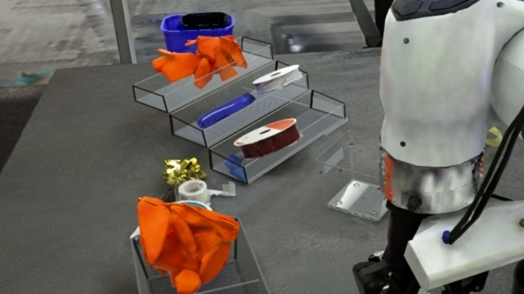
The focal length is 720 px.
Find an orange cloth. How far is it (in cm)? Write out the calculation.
Pixel: (213, 48)
Endpoints: (156, 71), (239, 45)
Apparent span = √((239 − 156)² + (71 − 45)²) = 87 px
Physical span ≈ 13.7 cm
Depth = focal length × physical span / apparent span = 720 × 13.7 / 87 = 113.4 cm
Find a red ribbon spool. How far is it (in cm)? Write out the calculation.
Pixel: (250, 142)
Endpoints: (240, 151), (297, 128)
Apparent span = √((297 − 240)² + (151 − 128)²) = 61 px
Physical span ≈ 9.0 cm
Depth = focal length × physical span / apparent span = 720 × 9.0 / 61 = 106.2 cm
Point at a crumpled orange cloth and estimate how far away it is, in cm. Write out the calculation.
Pixel: (184, 248)
Endpoints: (139, 237), (226, 261)
Apparent span = √((226 − 139)² + (261 − 237)²) = 90 px
Physical span ≈ 10.8 cm
Depth = focal length × physical span / apparent span = 720 × 10.8 / 90 = 86.4 cm
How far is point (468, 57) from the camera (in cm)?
52.2
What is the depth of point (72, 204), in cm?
100.0
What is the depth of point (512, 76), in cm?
53.8
